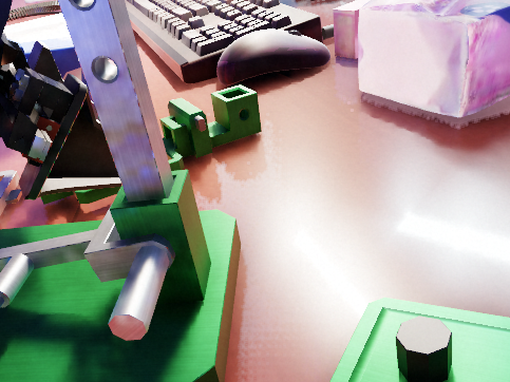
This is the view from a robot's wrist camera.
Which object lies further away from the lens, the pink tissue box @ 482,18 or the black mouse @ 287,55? the black mouse
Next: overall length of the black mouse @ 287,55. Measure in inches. 3.8 in
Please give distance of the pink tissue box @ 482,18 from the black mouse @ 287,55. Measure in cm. 17.0 cm
